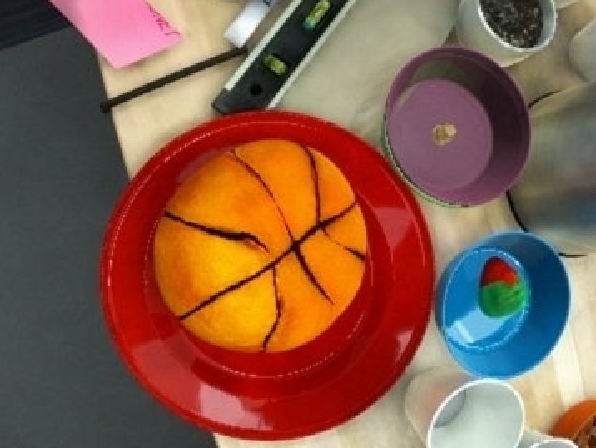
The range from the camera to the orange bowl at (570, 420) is 17.4 inches.
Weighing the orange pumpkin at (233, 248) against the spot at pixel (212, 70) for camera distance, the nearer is the orange pumpkin at (233, 248).
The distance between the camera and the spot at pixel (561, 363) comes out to 18.3 inches.
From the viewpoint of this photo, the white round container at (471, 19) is 16.2 inches away.
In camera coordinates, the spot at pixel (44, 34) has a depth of 53.2 inches.
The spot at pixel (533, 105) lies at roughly 17.8 inches from the camera.
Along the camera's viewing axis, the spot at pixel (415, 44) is 17.1 inches out.
